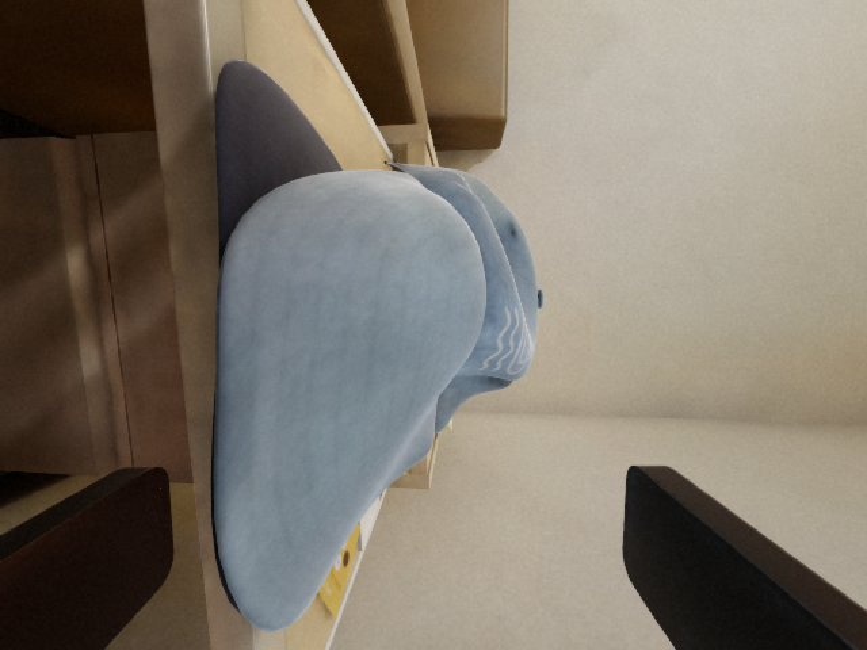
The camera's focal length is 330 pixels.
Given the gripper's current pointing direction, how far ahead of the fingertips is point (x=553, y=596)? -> 247mm.
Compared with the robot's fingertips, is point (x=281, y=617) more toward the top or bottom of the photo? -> Bottom.
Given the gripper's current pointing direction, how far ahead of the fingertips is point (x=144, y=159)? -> 287mm.
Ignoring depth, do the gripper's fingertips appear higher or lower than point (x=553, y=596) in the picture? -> Higher.
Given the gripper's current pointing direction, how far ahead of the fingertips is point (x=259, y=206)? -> 8mm.
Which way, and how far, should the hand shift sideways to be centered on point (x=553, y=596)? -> 131mm to the right.
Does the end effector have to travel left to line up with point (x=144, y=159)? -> Yes.
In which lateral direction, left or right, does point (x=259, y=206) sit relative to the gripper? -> Left.
